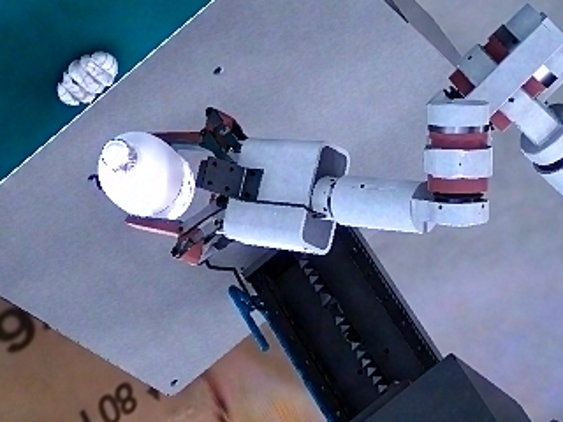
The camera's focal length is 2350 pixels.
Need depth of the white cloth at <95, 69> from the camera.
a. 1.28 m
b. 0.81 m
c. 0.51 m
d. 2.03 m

d

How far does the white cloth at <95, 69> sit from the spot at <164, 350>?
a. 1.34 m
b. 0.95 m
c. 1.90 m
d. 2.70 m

b

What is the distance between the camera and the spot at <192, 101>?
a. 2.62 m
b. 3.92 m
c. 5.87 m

a

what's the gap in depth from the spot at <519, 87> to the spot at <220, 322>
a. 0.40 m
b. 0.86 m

b

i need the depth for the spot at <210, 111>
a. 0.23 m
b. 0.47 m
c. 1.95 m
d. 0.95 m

c

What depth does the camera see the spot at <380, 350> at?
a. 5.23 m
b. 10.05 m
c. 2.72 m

c

